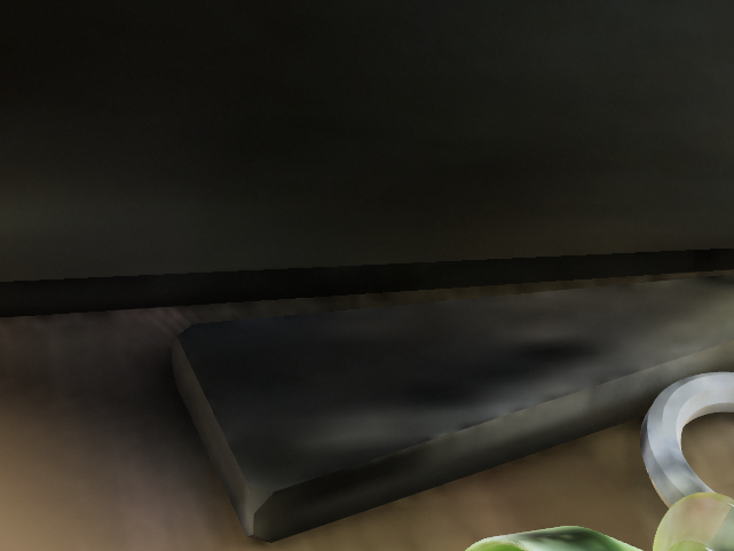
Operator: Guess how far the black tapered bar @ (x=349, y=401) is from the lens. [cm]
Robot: Maybe 59.0 cm.
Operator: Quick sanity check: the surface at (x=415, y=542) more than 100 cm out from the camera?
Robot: No.
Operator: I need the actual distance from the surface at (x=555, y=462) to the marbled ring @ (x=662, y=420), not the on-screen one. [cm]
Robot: It comes to 2.7 cm.
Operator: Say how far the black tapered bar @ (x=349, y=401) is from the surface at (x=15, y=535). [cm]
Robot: Around 8.5 cm.
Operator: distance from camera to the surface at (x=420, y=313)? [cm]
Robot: Its depth is about 62.7 cm.
